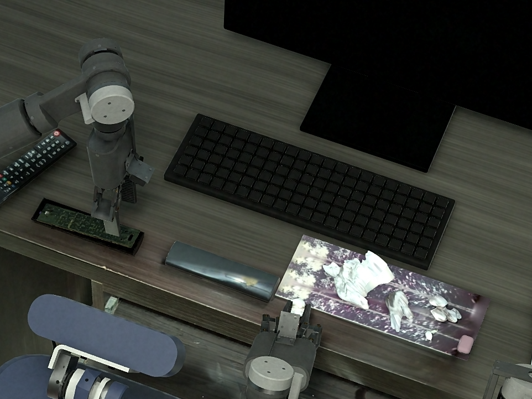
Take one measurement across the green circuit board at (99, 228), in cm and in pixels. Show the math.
Physical size ≈ 15.6 cm
Opposite edges: (40, 211), (135, 239)
Apparent size = sqrt((135 - 40)^2 + (239 - 211)^2) = 99 px
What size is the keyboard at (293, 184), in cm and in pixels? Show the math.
Physical size ≈ 43.8 cm
Opposite edges: (179, 145), (442, 235)
Apparent size = sqrt((442 - 179)^2 + (235 - 145)^2) = 278 px
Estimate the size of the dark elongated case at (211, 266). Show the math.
Physical size ≈ 17.3 cm
Opposite edges: (169, 251), (275, 290)
Apparent size = sqrt((275 - 169)^2 + (290 - 251)^2) = 113 px
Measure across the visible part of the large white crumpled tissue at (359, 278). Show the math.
Physical size ≈ 8.8 cm
Opposite edges: (337, 291), (387, 264)
Apparent size = sqrt((387 - 337)^2 + (291 - 264)^2) = 57 px
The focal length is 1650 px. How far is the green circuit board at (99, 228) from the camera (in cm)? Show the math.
Depth = focal length * physical size / apparent size = 1650 * 15.6 / 99 = 260.0 cm
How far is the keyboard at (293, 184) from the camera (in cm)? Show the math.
Depth = focal length * physical size / apparent size = 1650 * 43.8 / 278 = 260.0 cm
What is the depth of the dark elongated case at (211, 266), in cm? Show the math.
Depth = focal length * physical size / apparent size = 1650 * 17.3 / 113 = 252.6 cm
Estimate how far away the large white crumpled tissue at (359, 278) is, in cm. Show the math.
Depth = focal length * physical size / apparent size = 1650 * 8.8 / 57 = 254.7 cm
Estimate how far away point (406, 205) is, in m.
2.567
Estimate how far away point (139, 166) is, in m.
2.302
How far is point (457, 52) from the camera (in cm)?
247.8
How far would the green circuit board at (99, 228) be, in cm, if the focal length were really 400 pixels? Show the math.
Depth = focal length * physical size / apparent size = 400 * 15.6 / 99 = 63.0 cm
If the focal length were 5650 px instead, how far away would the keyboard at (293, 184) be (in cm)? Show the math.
Depth = focal length * physical size / apparent size = 5650 * 43.8 / 278 = 890.2 cm
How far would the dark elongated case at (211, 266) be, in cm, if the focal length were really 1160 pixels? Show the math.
Depth = focal length * physical size / apparent size = 1160 * 17.3 / 113 = 177.6 cm
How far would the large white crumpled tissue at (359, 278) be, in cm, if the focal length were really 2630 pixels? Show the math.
Depth = focal length * physical size / apparent size = 2630 * 8.8 / 57 = 406.0 cm
